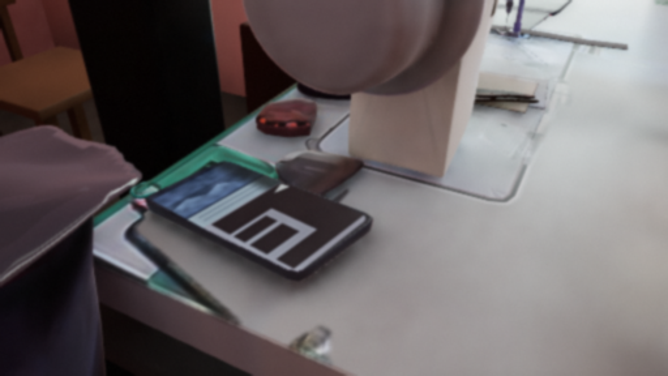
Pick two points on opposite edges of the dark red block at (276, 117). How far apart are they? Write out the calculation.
Physical size ≈ 5.8 cm
Endpoints: (255, 117), (315, 117)
Size in the image = 315 - 255 = 60 px
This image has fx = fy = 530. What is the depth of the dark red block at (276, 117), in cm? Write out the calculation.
Distance from the camera = focal length × physical size / size in the image = 530 × 5.8 / 60 = 51.2 cm
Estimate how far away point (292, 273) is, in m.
0.32
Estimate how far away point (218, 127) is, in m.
0.99
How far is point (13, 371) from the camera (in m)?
0.26
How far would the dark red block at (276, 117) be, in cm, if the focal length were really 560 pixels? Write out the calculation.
Distance from the camera = focal length × physical size / size in the image = 560 × 5.8 / 60 = 54.1 cm
